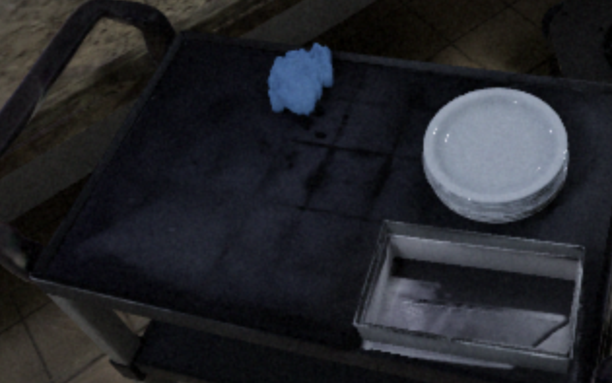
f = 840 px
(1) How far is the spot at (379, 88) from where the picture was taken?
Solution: 138 centimeters.
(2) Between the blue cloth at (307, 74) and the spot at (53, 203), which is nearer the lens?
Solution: The blue cloth at (307, 74).
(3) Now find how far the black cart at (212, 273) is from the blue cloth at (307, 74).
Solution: 36 centimeters.
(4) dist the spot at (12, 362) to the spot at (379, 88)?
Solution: 141 centimeters.
